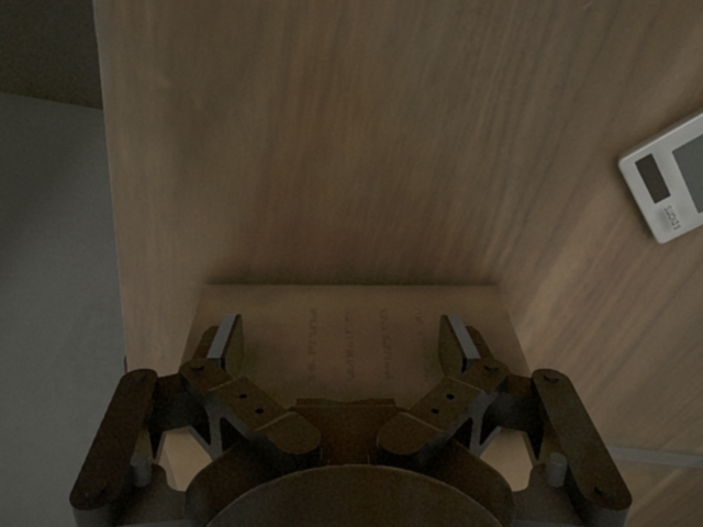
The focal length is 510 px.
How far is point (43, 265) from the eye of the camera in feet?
2.274

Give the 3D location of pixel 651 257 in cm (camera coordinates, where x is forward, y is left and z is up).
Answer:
(25.6, -14.7, 0.3)

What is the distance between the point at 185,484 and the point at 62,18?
1.061 meters

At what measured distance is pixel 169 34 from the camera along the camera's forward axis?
184 millimetres

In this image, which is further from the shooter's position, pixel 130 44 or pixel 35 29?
pixel 35 29

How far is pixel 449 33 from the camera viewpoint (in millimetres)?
187

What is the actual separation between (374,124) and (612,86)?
3.67 inches

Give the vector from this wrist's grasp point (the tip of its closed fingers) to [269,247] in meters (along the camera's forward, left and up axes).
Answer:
(0.020, 0.035, 0.036)

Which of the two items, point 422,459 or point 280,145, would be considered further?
point 280,145

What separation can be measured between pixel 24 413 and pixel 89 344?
10.7 centimetres

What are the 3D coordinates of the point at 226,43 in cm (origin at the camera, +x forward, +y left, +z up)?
(18.6, 4.6, 8.2)

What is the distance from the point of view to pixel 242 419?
140 millimetres

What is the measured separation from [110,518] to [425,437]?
0.261 ft

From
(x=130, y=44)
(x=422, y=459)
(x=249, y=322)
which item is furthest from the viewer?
(x=249, y=322)

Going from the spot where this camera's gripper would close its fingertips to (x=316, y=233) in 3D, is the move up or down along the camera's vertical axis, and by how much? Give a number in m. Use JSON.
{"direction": "up", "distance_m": 0.043}

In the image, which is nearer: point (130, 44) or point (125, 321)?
point (130, 44)

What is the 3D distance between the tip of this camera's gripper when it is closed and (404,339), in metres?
0.030

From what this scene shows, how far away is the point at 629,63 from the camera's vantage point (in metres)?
0.197

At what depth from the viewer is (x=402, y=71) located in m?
0.195

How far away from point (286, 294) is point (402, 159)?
0.088m

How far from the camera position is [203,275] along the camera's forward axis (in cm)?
25.5

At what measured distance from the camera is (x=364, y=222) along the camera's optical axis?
238mm

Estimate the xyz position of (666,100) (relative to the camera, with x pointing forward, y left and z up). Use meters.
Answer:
(0.206, -0.124, 0.065)

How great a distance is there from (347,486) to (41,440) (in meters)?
0.542

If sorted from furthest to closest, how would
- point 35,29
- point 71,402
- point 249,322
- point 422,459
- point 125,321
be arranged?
1. point 35,29
2. point 71,402
3. point 125,321
4. point 249,322
5. point 422,459

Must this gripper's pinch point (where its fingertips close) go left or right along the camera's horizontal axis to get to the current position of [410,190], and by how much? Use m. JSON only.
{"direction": "right", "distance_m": 0.031}

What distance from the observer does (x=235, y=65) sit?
0.191 metres
